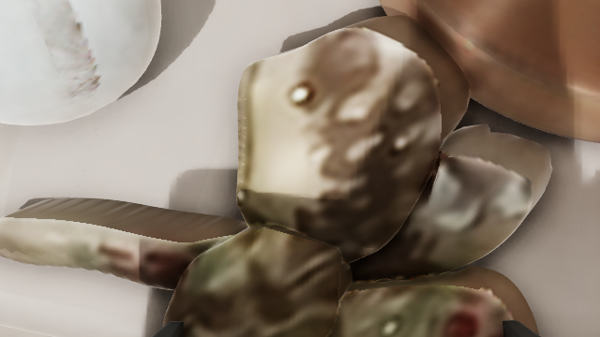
[INFO] the spot at [502, 175] camera range (inches): 4
[INFO] the spot at [273, 136] distance from lens (inches): 4
[INFO] the glossy brown ornament at [335, 209] camera depth (inches): 4
[INFO] the spot at [337, 155] depth value (inches): 4
[INFO] estimated depth of the spot at [505, 168] (inches): 4
